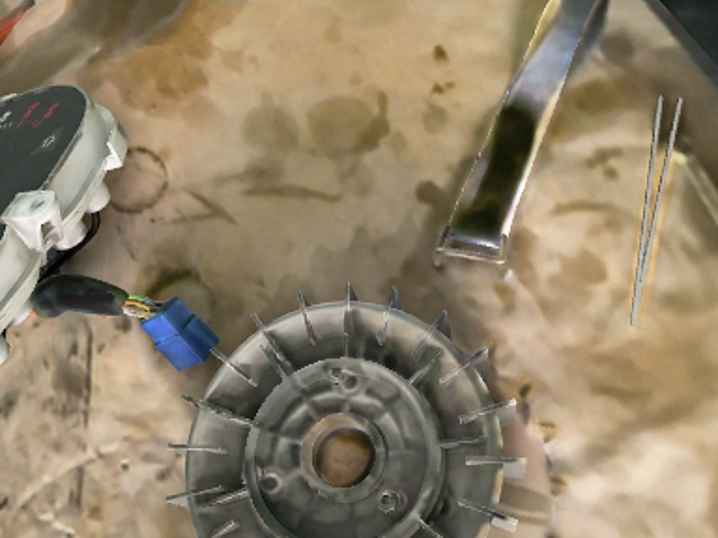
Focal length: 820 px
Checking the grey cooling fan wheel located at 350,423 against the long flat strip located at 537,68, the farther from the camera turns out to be the long flat strip.
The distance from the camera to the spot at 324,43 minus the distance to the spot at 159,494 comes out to 6.6 cm.
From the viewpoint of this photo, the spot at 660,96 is 41.2 cm away.
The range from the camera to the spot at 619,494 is 35.0 cm.
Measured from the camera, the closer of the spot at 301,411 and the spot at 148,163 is the spot at 301,411.
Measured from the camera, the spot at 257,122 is 43.8 cm away.
